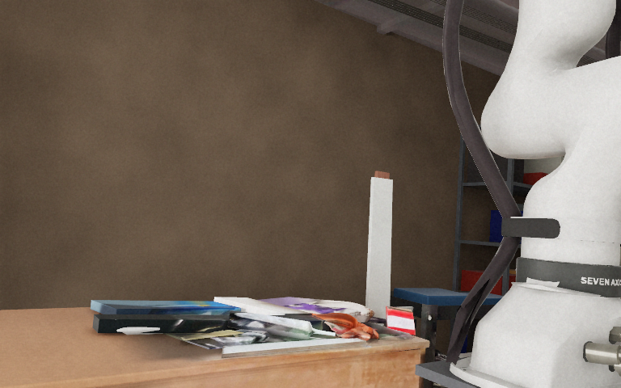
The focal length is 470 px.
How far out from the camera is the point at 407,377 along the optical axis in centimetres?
123.3

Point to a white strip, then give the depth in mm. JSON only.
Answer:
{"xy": [335, 343], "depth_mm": 1120}

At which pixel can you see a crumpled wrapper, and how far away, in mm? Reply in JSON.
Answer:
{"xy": [254, 337], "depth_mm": 1077}

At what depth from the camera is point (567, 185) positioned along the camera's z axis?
0.550 metres

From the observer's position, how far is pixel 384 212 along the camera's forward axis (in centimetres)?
176.1

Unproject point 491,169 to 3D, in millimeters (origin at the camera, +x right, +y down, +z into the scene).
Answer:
(241, -33, 621)

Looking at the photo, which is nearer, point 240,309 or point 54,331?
point 54,331

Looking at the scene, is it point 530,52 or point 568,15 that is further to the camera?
point 530,52

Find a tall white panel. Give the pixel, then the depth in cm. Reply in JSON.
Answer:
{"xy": [379, 242], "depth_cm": 174.7}

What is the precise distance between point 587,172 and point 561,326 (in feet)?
0.583

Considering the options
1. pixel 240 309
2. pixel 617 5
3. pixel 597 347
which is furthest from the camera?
pixel 240 309

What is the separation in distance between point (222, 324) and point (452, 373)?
0.729 meters

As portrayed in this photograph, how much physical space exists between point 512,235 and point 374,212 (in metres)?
1.130

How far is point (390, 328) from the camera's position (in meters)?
1.309

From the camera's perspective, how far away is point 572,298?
1.727 feet

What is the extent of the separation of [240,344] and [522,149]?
2.381 ft

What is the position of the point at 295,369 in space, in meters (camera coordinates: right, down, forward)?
(-0.034, 0.393, 1.047)

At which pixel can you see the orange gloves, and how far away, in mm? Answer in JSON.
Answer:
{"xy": [349, 320], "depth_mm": 1234}

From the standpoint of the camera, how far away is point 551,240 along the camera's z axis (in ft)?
1.832

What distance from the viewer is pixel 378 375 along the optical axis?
1177 mm

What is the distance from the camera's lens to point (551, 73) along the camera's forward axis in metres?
0.604

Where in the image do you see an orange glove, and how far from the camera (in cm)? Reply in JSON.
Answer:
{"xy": [366, 331], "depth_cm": 120.6}
